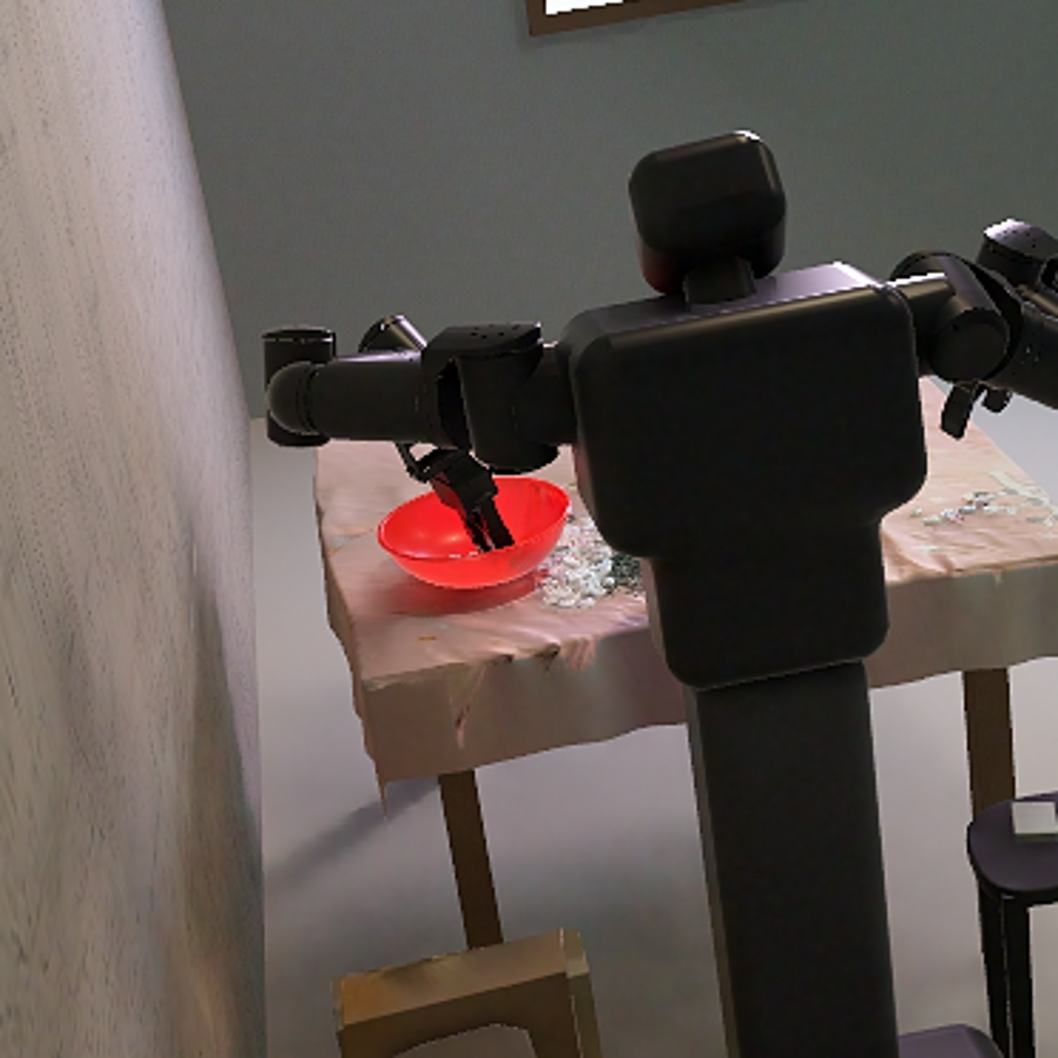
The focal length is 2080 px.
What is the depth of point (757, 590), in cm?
206.1
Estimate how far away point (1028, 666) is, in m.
3.780
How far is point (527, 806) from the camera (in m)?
3.589
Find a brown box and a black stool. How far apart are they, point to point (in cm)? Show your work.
Brown box: at (470, 985), depth ≈ 244.1 cm
Black stool: at (1002, 891), depth ≈ 247.1 cm
Offset in the image plane ≈ 64.2 cm
Depth offset = 247.1 - 244.1 = 3.0 cm
Straight-line distance = √(offset in the image plane² + depth offset²) = √(64.2² + 3.0²) = 64.3 cm
